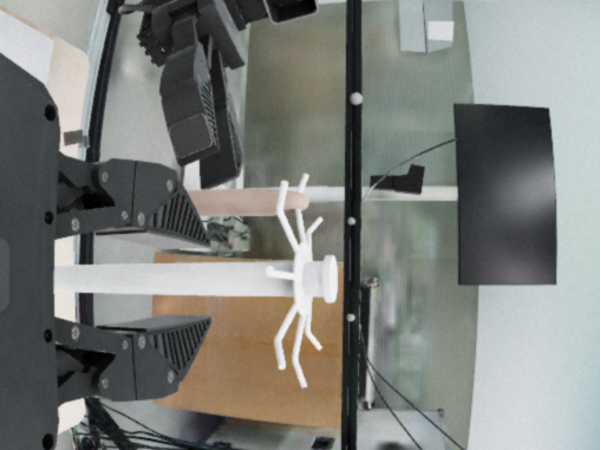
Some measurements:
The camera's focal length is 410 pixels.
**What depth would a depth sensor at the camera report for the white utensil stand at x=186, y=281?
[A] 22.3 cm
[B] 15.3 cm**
A

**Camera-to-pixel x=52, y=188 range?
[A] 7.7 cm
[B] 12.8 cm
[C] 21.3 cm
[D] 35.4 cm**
A

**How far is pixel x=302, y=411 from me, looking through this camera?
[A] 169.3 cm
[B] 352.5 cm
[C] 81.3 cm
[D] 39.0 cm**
A

